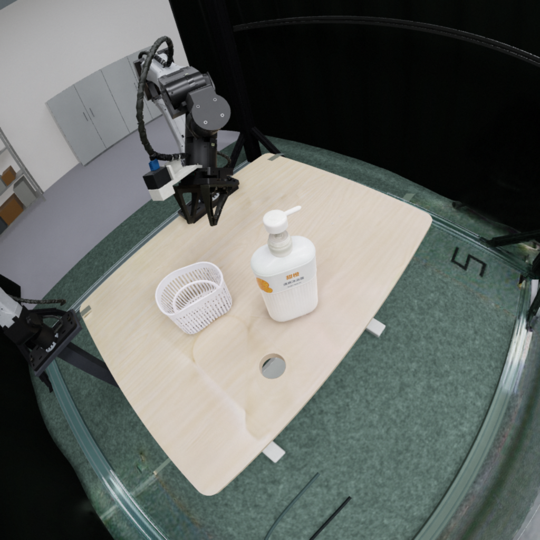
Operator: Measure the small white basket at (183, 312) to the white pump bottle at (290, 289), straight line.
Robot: 0.200 m
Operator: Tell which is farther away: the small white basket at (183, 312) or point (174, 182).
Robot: the small white basket at (183, 312)
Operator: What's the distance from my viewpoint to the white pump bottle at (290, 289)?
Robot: 0.444 m
